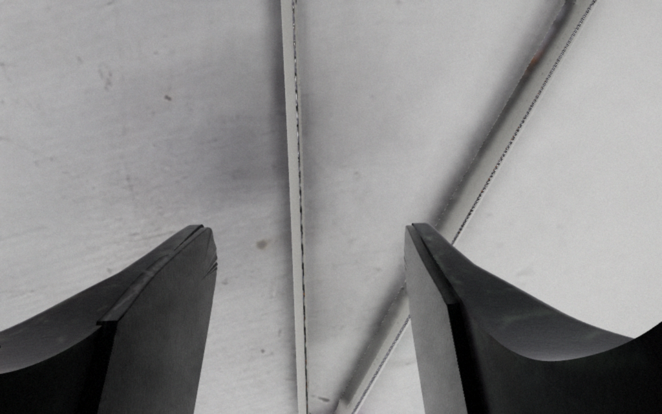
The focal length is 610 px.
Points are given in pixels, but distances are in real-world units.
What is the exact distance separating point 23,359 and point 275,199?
6.02 inches

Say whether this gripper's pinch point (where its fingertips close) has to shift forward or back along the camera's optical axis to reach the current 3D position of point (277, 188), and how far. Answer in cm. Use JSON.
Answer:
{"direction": "forward", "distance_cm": 7.7}

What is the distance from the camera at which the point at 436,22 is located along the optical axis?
0.196m

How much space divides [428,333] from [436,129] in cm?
10.9

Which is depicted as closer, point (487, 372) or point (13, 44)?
point (487, 372)

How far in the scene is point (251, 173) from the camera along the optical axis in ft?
0.707

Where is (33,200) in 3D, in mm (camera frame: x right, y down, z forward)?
(-107, -2, 219)

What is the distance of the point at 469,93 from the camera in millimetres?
205

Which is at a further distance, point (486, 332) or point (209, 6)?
point (209, 6)

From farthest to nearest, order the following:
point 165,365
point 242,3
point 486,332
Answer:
point 242,3
point 165,365
point 486,332

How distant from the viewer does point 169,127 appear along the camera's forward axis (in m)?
0.209

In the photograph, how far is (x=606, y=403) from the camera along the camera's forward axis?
0.146ft

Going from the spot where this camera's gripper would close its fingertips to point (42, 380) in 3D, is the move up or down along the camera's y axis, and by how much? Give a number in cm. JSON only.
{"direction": "down", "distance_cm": 1.7}

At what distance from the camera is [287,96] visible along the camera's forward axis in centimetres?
18.4

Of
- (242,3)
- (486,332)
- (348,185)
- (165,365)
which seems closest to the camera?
(486,332)

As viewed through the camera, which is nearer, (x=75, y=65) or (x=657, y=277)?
(x=75, y=65)

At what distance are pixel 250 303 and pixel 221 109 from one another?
0.077m

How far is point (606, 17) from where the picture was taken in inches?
7.72

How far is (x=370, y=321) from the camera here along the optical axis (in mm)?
240

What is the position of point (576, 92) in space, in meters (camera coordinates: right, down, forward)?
(0.083, -0.039, 0.205)

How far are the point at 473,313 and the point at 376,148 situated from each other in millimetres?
131

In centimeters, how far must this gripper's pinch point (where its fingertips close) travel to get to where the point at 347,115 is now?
7.6

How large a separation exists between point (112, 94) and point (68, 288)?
0.079 meters

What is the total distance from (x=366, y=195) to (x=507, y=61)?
0.216ft

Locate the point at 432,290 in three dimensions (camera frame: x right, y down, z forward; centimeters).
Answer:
(1.8, 1.5, 10.8)

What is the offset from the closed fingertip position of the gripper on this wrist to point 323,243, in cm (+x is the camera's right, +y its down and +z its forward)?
(0.4, 1.1, 8.6)

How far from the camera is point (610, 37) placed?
0.198 metres
